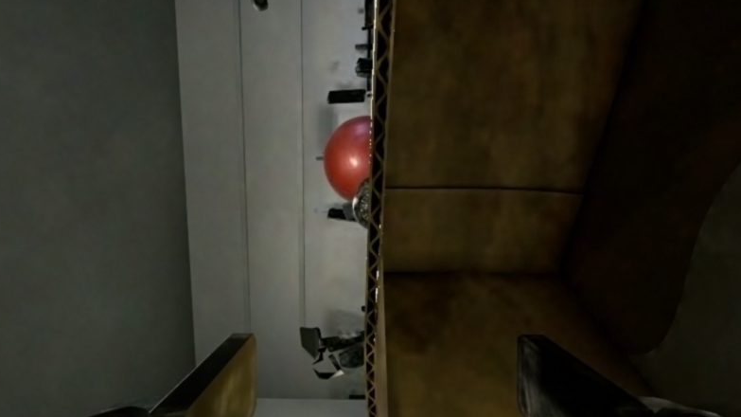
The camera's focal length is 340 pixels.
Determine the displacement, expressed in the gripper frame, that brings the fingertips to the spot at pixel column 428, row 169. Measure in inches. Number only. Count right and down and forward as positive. [+1.9, -3.0, +7.4]
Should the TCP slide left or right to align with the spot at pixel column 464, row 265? right
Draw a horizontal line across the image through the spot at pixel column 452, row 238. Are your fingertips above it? no
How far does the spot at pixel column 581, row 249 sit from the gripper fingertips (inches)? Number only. 10.8
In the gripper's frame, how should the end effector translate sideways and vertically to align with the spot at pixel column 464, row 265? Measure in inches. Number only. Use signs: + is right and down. [+3.6, +0.5]
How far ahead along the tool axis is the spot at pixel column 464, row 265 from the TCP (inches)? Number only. 9.1
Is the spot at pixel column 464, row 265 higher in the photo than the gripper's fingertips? yes
